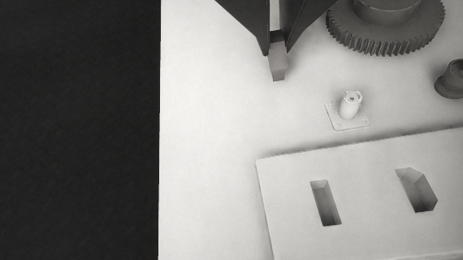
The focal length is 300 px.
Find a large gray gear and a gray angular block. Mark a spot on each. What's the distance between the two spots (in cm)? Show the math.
Large gray gear: at (355, 13), depth: about 18.4 cm
Gray angular block: at (275, 58), depth: about 16.5 cm
Difference across the image: about 6.1 cm
Depth difference = 18.4 - 16.5 = 1.9 cm
Total distance = sqrt(difference across the image^2 + depth difference^2) = sqrt(6.1^2 + 1.9^2) = 6.4 cm
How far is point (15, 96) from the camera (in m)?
0.226
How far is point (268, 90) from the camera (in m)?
0.177
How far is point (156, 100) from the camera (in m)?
0.197
